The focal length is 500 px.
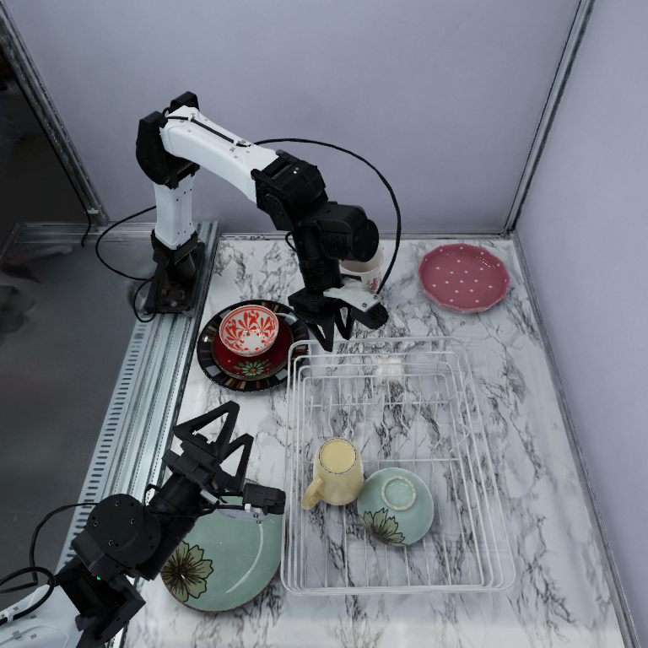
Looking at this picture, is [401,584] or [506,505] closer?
[401,584]

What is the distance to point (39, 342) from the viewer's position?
1.062m

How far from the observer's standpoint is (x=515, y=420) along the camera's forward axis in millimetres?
912

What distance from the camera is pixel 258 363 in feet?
3.246

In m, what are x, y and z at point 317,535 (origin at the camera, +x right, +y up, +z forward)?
(-0.010, -0.338, 0.803)

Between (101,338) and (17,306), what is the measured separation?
0.236 meters

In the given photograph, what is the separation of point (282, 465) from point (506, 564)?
388mm

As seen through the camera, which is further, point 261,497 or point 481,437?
point 481,437

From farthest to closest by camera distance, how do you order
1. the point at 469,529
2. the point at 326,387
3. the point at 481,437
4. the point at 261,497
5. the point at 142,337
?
1. the point at 142,337
2. the point at 326,387
3. the point at 481,437
4. the point at 469,529
5. the point at 261,497

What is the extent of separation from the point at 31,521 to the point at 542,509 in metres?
0.843

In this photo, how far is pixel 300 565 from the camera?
0.752m

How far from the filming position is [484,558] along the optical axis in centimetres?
77.4

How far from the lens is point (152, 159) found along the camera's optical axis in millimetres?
763

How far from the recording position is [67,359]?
103.3cm

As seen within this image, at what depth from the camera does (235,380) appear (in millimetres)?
957

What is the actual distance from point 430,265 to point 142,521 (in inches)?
33.13

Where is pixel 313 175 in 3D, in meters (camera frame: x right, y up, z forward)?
(-0.014, 0.198, 0.669)
